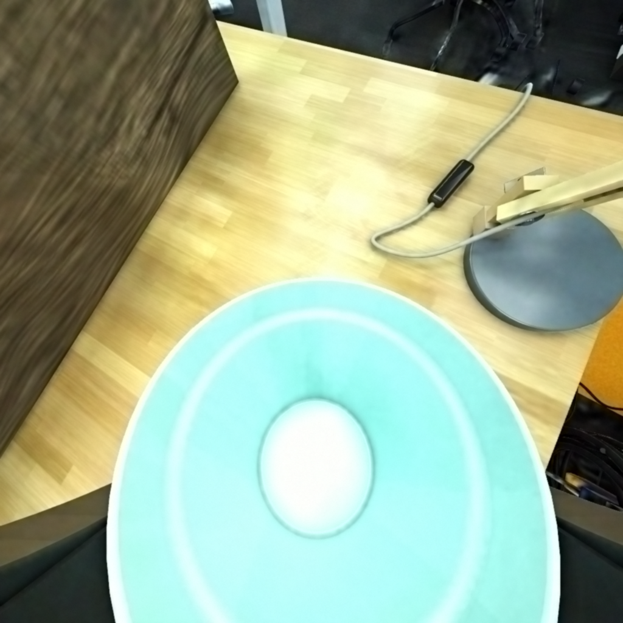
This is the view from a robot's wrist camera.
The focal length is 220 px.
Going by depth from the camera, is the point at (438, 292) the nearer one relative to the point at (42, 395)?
yes
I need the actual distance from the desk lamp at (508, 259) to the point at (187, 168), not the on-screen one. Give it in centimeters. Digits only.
43.1
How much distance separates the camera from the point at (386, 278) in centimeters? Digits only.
25.5
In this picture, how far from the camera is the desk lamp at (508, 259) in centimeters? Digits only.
22.9
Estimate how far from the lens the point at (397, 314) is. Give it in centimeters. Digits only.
6.5
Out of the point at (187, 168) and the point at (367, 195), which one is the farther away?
point at (187, 168)
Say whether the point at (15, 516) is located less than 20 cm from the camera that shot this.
no
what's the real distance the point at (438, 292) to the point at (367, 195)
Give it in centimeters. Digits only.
14.8
